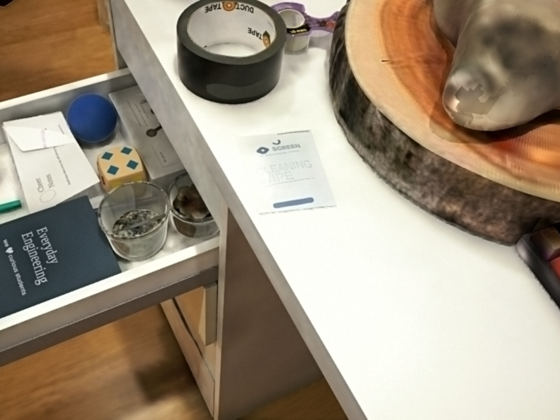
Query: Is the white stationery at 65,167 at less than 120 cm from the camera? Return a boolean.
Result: true
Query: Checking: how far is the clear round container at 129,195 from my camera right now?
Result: 75.7 cm
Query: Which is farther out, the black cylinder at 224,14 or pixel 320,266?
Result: the black cylinder at 224,14
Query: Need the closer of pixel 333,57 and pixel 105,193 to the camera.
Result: pixel 333,57
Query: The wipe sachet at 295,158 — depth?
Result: 53.8 cm
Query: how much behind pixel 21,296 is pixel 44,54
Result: 100.6 cm
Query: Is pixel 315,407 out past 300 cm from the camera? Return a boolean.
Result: false
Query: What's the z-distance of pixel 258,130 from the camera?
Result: 55.8 cm
